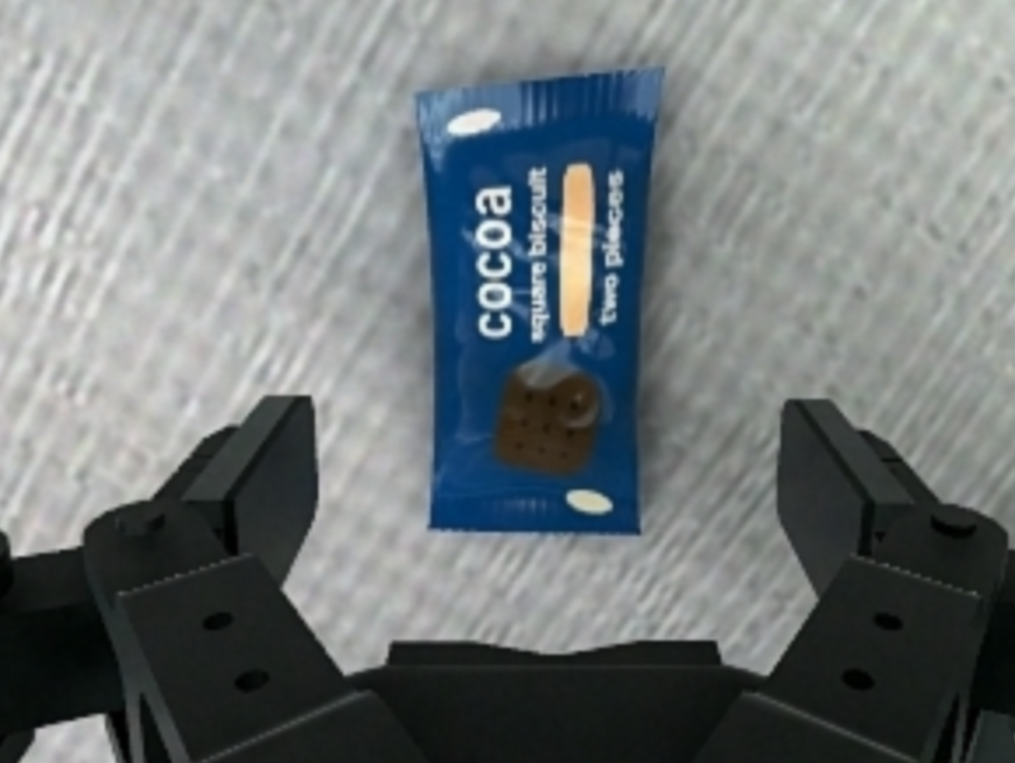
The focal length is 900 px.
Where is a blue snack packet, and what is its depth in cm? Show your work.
Position in the image: (547, 334)
Opposite edges: (539, 81), (539, 531)
Size in pixels = 531 - 81 = 450 px
Real size ≈ 11.4 cm
Distance from the camera = focal length · real size / size in pixels = 900 · 11.4 / 450 = 22.8 cm
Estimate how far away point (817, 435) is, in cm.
13.0
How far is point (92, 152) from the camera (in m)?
0.213
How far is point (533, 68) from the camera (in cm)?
21.3
